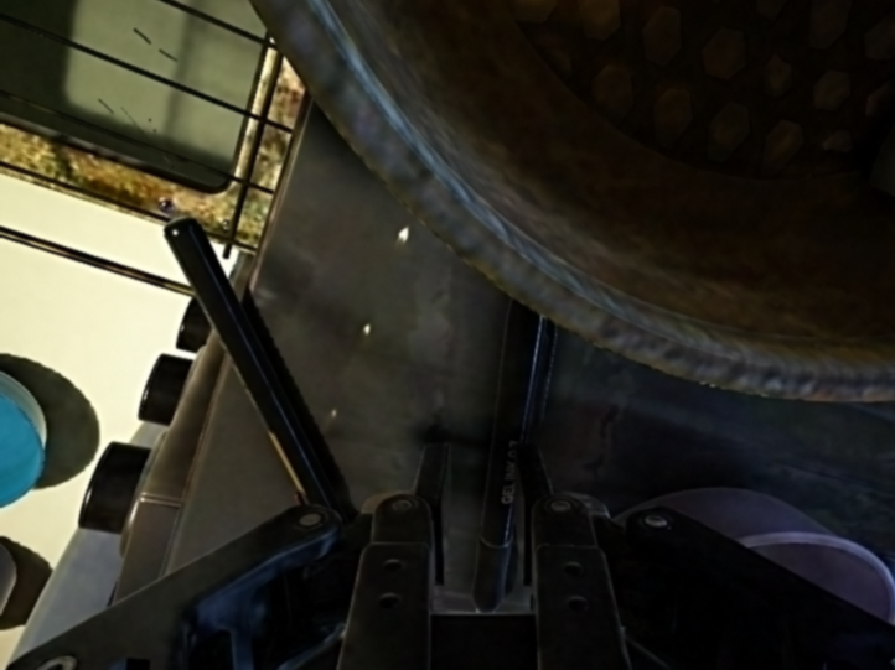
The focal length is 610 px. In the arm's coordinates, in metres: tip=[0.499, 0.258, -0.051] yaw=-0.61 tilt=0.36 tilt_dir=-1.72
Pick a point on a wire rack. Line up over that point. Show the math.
Wire rack: at (175, 4)
Spot straight below the gripper: (474, 452)
Offset right in the image ≈ -0.087 m
Offset up in the image ≈ 0.120 m
Image right, in the arm's axes = (cos(yaw), sin(yaw)) = (cos(-0.61), sin(-0.61)) = (0.820, -0.573)
Image up, in the arm's axes = (-sin(yaw), cos(yaw)) = (0.573, 0.820)
Move = offset right · image right + offset up · image up = -0.087 · (0.820, -0.573) + 0.120 · (0.573, 0.820) = (-0.003, 0.148) m
New position = tip + move = (0.499, 0.258) + (-0.003, 0.148) = (0.496, 0.406) m
Distance to move = √((-0.003)² + 0.148²) = 0.148 m
Lined up before the move (within 0.02 m)? 0.148 ≥ 0.02, so no
